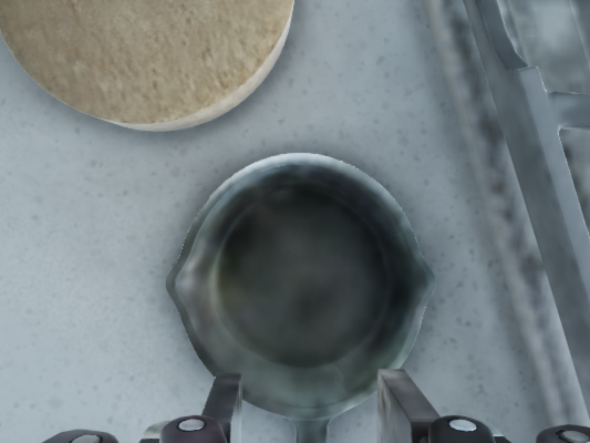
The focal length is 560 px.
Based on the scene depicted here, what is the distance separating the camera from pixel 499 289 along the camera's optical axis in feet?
0.769

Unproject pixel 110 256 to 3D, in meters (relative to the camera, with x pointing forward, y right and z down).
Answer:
(0.230, -0.077, 0.015)

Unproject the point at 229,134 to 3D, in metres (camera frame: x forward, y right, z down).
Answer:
(0.233, -0.027, -0.036)

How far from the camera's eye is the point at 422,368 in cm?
23.3

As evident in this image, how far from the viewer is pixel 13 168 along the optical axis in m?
0.230

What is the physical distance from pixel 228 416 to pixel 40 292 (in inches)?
5.73

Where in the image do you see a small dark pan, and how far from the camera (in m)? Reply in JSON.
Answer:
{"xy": [318, 330], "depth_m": 0.228}

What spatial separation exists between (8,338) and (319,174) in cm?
14.5

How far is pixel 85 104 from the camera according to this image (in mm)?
199

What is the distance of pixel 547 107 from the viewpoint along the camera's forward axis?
191 mm

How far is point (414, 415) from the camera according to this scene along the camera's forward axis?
0.118 meters

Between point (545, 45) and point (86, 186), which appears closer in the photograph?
point (86, 186)

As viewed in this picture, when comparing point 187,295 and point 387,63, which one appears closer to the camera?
point 187,295

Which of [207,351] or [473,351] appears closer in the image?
[207,351]

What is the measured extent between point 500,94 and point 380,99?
4.9 centimetres

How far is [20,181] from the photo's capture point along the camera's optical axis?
230 mm

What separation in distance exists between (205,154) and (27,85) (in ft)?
0.264

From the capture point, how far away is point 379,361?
0.212 meters
